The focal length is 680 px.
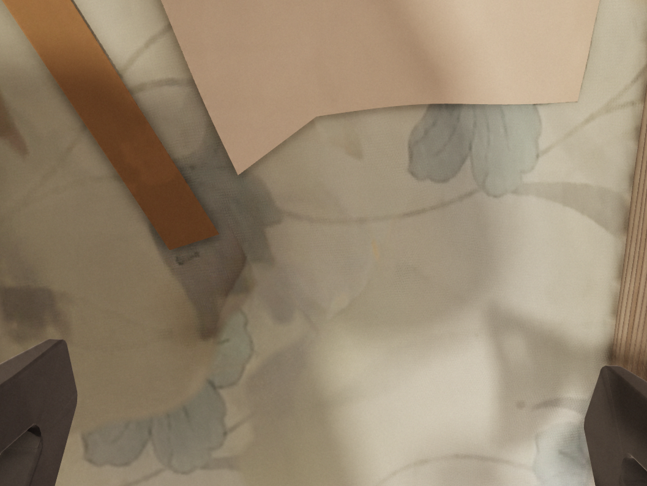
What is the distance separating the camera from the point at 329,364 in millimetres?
366

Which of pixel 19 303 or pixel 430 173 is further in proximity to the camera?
pixel 430 173

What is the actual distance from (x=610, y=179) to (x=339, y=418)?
0.200 meters

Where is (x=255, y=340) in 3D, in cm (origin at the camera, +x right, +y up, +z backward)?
(-3.5, -5.1, -35.2)

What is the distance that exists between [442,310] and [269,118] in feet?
0.465

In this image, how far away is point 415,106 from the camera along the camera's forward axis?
1.125 feet

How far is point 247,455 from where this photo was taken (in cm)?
36.6

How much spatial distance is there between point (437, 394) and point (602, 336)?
0.105m

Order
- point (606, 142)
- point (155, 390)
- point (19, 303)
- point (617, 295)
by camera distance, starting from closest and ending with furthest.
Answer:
point (19, 303)
point (155, 390)
point (606, 142)
point (617, 295)

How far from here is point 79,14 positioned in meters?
0.295

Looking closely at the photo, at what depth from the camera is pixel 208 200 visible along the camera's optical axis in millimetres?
329

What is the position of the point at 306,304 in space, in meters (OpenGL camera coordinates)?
(-0.009, -0.032, -0.354)

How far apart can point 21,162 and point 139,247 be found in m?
0.065

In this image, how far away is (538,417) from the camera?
40.7 cm

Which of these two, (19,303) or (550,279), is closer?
(19,303)

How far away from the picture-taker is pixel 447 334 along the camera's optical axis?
37.9cm

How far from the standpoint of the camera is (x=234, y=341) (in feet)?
1.144

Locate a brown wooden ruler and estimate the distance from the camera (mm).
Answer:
(166, 203), 322 mm
